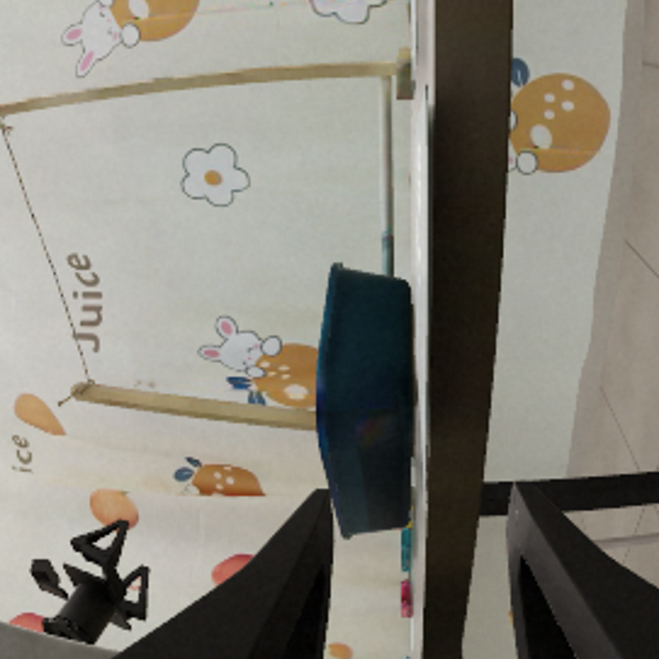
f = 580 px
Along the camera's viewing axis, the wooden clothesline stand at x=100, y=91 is 51.7 cm out.
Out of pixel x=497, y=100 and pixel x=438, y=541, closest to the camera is pixel x=497, y=100.
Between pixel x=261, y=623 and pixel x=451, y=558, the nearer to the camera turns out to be pixel x=261, y=623.
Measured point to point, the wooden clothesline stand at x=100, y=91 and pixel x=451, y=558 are 52.6 cm apart.
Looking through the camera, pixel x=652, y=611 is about 5.5 cm away.
